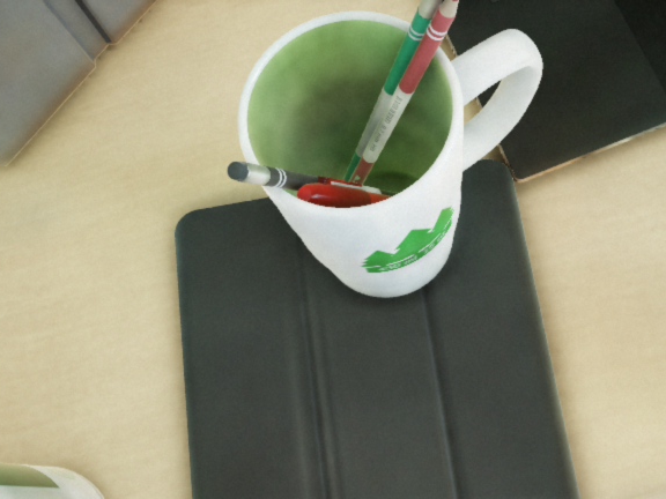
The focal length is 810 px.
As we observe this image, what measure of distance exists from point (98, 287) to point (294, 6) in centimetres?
21.1

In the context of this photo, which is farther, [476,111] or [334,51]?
[476,111]

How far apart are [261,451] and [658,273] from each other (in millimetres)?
230

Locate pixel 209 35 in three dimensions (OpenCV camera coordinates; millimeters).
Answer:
(-78, -136, 518)

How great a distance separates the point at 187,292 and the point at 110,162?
0.348 ft

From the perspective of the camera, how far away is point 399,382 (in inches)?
16.56

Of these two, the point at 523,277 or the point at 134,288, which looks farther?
the point at 134,288

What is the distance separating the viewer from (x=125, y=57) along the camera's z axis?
0.523 metres

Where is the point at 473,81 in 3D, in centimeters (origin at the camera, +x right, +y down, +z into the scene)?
(5.6, -6.7, 32.3)

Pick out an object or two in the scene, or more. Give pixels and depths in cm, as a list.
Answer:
- white mug [404, 246]: 33.8 cm
- writing utensil [300, 179]: 30.2 cm
- red pencil [377, 146]: 36.4 cm

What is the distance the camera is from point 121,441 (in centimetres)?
44.8

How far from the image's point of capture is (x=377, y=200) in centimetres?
35.1

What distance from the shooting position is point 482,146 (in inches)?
15.28

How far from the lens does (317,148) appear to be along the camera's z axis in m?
0.397

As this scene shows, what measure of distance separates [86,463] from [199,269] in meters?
0.121

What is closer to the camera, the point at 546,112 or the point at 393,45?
the point at 393,45

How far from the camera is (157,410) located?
1.477 feet

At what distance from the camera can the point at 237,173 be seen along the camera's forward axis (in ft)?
0.872
